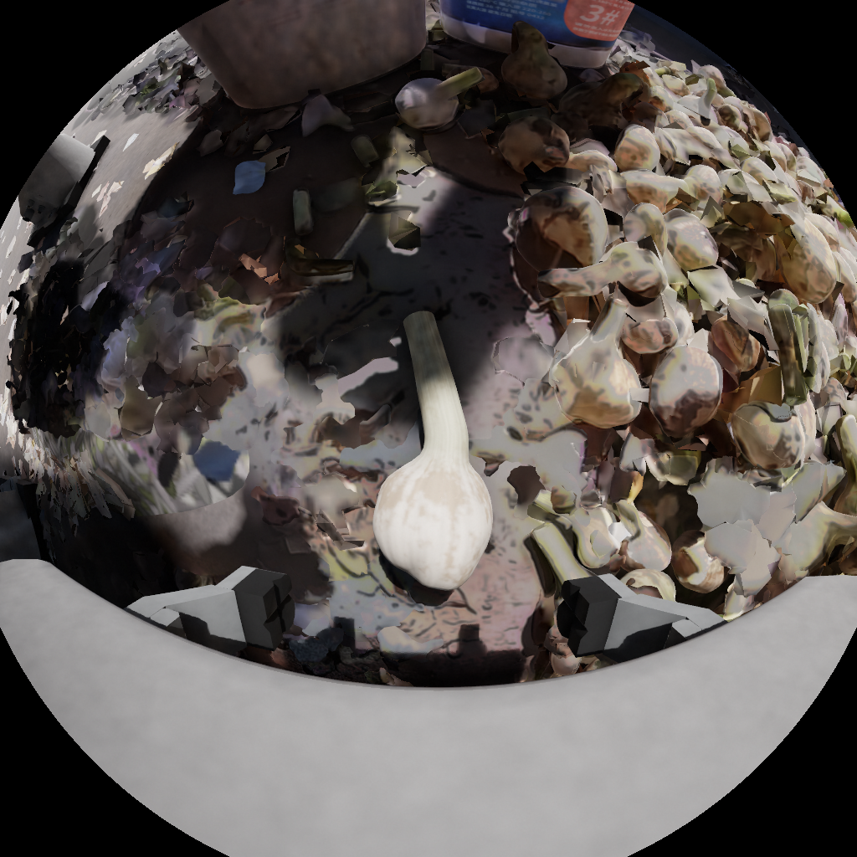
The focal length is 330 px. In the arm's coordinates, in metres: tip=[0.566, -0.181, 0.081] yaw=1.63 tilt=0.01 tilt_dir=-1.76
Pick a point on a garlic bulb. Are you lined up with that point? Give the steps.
Garlic bulb: pixel (524, 76)
Going straight down, the gripper lands at: (428, 537)
Gap right in the picture ≈ 0.081 m
Gap up in the picture ≈ 0.381 m
Picture right, in the arm's axes = (cos(yaw), sin(yaw)) = (cos(1.63), sin(1.63)) = (-0.059, 0.998)
Picture up, in the arm's axes = (-sin(yaw), cos(yaw)) = (-0.998, -0.059)
Move = gap right * picture right + gap up * picture up = 0.081 * (-0.059, 0.998) + 0.381 * (-0.998, -0.059) = (-0.385, 0.058) m
Goal = tip + move = (0.566, -0.181) + (-0.385, 0.058) = (0.181, -0.123) m
Distance to move = sqrt((-0.385)^2 + 0.058^2) = 0.389 m
Lined up (within 0.02 m)? 0.389 >= 0.02, so no
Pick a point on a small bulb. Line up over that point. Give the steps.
Small bulb: pixel (422, 94)
Going straight down, the gripper lands at: (428, 537)
Gap right in the picture ≈ -0.013 m
Gap up in the picture ≈ 0.318 m
Picture right, in the arm's axes = (cos(yaw), sin(yaw)) = (cos(1.63), sin(1.63)) = (-0.059, 0.998)
Picture up, in the arm's axes = (-sin(yaw), cos(yaw)) = (-0.998, -0.059)
Move = gap right * picture right + gap up * picture up = -0.013 * (-0.059, 0.998) + 0.318 * (-0.998, -0.059) = (-0.317, -0.032) m
Goal = tip + move = (0.566, -0.181) + (-0.317, -0.032) = (0.249, -0.213) m
Distance to move = sqrt((-0.317)^2 + (-0.032)^2) = 0.319 m
Lined up before the move (within 0.02 m)? 0.319 >= 0.02, so no
